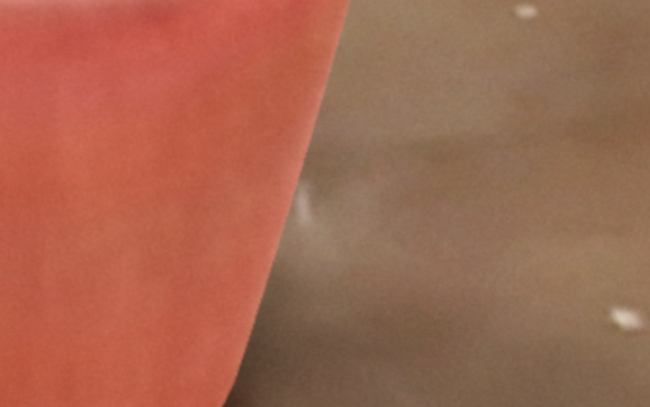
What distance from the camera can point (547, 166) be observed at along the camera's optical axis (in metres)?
0.582

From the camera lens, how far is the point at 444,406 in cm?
55.1

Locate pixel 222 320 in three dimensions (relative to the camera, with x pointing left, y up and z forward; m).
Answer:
(0.011, -0.012, 0.515)

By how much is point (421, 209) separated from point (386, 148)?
0.035 feet

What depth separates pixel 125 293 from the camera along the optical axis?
49.8 cm

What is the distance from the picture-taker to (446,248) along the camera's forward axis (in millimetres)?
570

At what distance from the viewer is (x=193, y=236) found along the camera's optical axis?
1.632 feet

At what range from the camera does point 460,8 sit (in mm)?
602

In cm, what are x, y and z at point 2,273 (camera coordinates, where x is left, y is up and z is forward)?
(3.2, -0.7, 49.1)

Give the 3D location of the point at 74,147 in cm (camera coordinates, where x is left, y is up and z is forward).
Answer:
(2.4, 0.5, 47.8)

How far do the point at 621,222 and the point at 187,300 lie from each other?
0.280 ft

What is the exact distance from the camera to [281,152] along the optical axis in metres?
0.501

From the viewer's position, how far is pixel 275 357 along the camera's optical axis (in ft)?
1.816

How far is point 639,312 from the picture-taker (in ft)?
1.854

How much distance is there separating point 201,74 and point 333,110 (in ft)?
0.356
